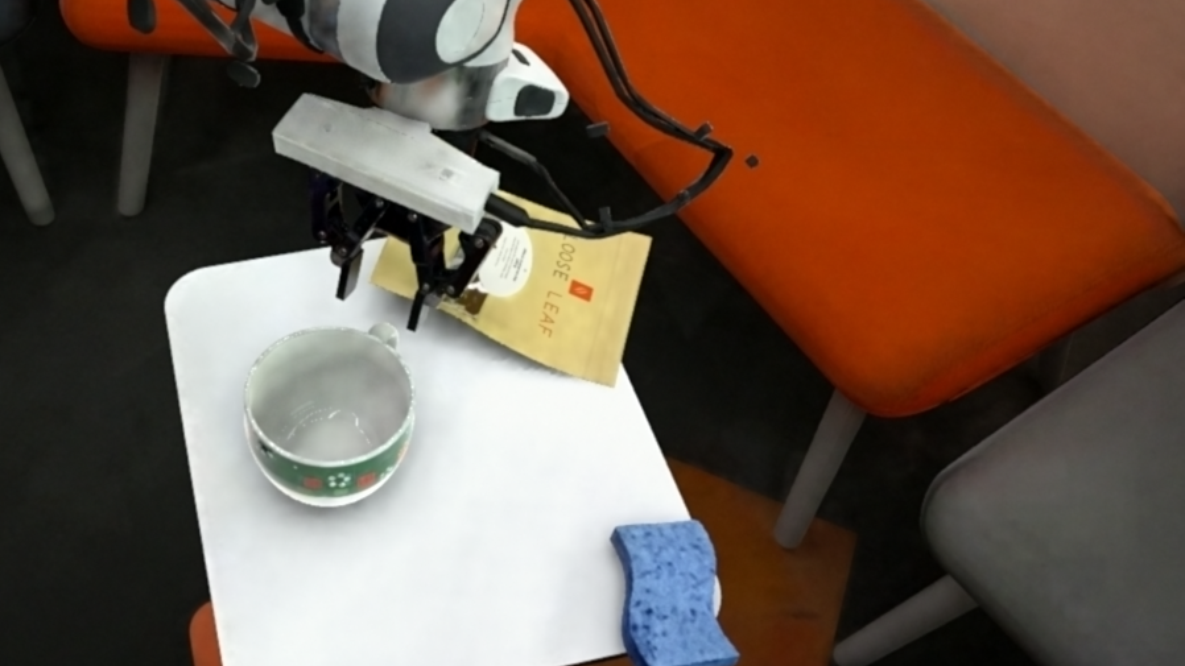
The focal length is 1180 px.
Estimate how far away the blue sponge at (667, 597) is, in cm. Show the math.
Physical size ≈ 6.6 cm
Edge pixels: (624, 604), (713, 590)
Size in the image = sqrt((713 - 624)^2 + (604 - 590)^2) = 90 px
Distance from the camera = focal length * physical size / size in the image = 1180 * 6.6 / 90 = 86.5 cm
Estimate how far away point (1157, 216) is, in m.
1.485
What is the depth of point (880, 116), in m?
1.527
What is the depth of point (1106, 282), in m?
1.428
